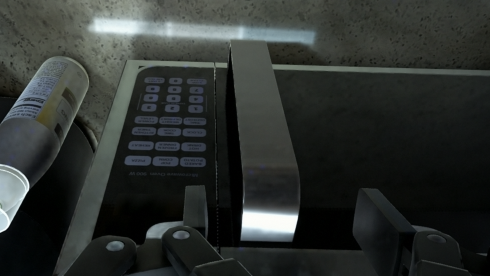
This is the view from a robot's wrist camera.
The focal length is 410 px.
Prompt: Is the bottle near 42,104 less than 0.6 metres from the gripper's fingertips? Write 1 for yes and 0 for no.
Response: 1

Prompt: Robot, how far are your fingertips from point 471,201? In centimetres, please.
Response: 16.6

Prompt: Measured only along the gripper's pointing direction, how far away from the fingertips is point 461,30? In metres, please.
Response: 0.276

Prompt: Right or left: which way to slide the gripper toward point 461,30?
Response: right

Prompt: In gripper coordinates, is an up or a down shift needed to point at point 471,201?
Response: down

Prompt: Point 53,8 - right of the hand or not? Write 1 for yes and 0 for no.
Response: 0

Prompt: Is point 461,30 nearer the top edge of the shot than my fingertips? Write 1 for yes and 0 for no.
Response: 1

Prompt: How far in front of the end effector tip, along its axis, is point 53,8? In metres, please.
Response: 0.274

